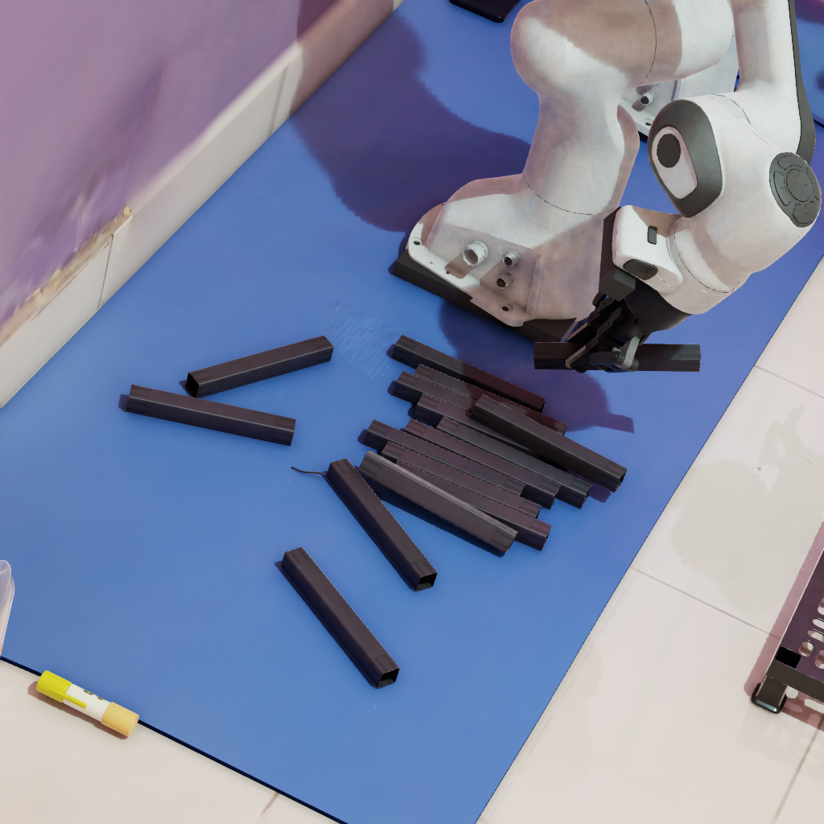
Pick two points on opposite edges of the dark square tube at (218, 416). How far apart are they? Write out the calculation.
Physical size ≈ 16.8 cm
Edges: (128, 397), (293, 432)
Size in the image = √((293 − 128)² + (432 − 397)²) = 169 px
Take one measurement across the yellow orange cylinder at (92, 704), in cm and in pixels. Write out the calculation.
Physical size ≈ 6.8 cm
Edges: (66, 692), (135, 726)
Size in the image = √((135 − 66)² + (726 − 692)²) = 77 px
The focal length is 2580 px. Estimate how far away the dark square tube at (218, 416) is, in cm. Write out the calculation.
Distance from the camera = focal length × physical size / size in the image = 2580 × 16.8 / 169 = 256.5 cm
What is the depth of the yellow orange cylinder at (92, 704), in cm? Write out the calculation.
Distance from the camera = focal length × physical size / size in the image = 2580 × 6.8 / 77 = 227.8 cm
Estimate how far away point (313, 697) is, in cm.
235.5
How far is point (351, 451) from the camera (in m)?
2.619
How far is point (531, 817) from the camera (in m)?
2.314
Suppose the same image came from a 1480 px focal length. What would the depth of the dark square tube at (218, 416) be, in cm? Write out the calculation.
Distance from the camera = focal length × physical size / size in the image = 1480 × 16.8 / 169 = 147.1 cm
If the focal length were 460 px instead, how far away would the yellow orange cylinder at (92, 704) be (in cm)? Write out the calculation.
Distance from the camera = focal length × physical size / size in the image = 460 × 6.8 / 77 = 40.6 cm
